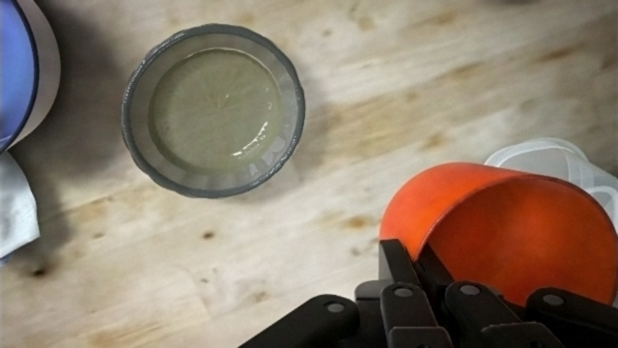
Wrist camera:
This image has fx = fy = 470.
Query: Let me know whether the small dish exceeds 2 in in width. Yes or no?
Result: Yes.
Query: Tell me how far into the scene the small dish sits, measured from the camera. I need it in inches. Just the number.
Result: 10.4
